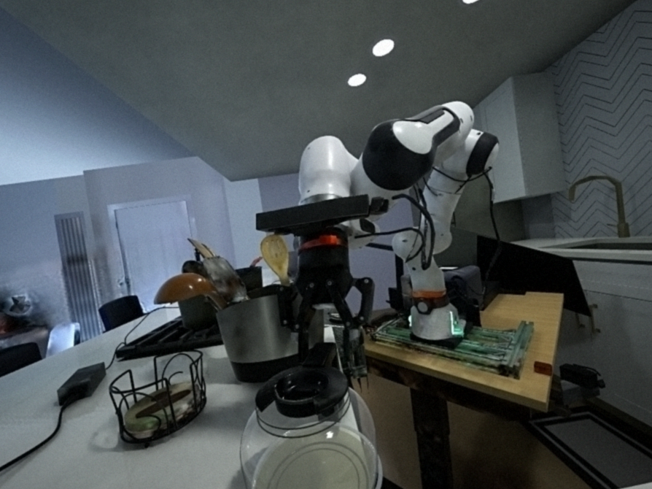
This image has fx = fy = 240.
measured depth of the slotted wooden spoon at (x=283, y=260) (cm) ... 58
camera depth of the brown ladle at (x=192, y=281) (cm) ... 37
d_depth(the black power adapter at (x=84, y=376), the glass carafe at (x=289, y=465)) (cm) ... 32
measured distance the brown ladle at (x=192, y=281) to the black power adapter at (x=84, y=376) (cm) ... 41
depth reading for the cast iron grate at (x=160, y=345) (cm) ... 68
